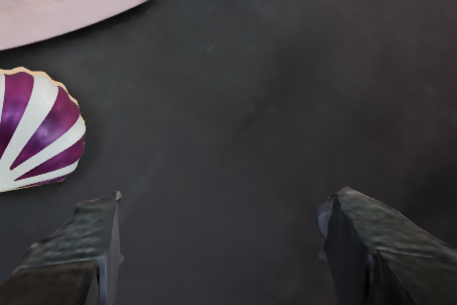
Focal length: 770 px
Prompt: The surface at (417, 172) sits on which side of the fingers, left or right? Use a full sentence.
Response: The side of the gripper that the surface at (417, 172) is on is the right.

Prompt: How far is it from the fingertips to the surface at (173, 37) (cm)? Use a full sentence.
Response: Measured from the fingertips, the surface at (173, 37) is 23.5 centimetres away.

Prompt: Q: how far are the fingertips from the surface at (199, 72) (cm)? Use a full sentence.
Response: The surface at (199, 72) sits 23.7 centimetres from the gripper's fingertips.

